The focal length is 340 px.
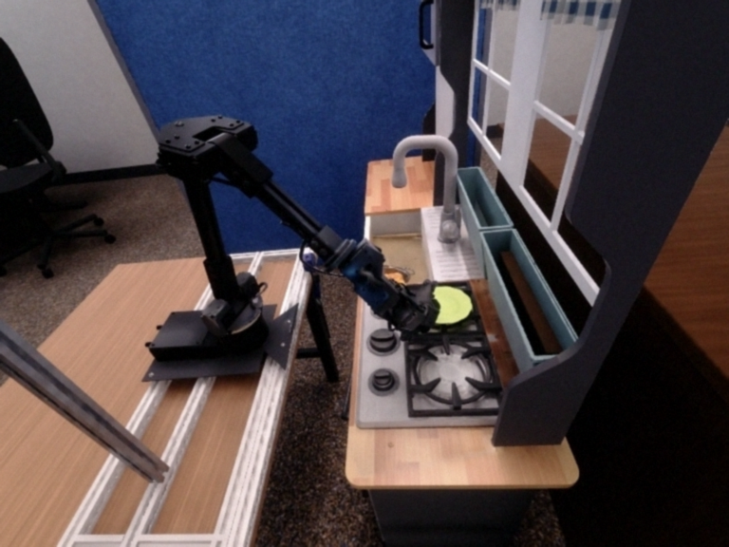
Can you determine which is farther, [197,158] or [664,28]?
[197,158]

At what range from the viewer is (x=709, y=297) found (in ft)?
1.361

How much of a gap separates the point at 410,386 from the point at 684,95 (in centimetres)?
42.3

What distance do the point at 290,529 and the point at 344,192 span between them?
112.6cm

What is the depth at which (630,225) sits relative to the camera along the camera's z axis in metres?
0.237

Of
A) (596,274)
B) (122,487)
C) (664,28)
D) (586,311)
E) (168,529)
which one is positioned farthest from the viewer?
(586,311)

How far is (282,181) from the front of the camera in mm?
1389

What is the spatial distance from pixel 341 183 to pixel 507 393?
1.151 meters

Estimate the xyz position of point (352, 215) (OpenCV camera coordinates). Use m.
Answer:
(-0.051, -0.252, 1.473)

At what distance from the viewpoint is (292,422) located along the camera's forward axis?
1.081 m

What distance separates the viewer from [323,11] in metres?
1.036

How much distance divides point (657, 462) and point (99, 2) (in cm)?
172.3

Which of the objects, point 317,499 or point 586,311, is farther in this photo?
point 317,499

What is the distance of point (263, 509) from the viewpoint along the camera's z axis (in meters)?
0.900

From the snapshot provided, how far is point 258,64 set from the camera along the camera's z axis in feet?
3.705

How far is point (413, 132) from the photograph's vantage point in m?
1.248

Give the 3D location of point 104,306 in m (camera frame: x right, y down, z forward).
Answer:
(-0.604, 0.076, 0.794)

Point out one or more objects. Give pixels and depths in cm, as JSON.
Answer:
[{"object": "stove knob", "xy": [382, 343], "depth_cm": 57.8}, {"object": "faucet", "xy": [421, 141], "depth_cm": 69.6}]
